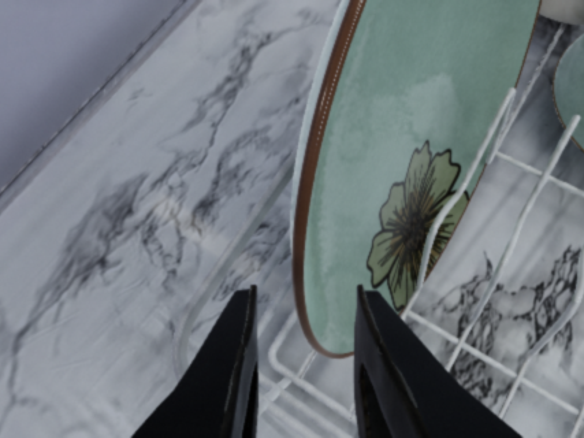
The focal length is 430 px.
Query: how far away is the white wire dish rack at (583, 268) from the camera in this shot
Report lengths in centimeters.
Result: 17.4 centimeters
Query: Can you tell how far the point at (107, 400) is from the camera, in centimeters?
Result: 24.8 centimeters
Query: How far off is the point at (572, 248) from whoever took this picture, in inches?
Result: 10.3 inches
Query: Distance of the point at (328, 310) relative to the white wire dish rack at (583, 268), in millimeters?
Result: 102 millimeters
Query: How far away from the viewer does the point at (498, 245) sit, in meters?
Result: 0.264 meters
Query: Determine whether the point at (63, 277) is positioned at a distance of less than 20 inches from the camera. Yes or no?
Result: Yes
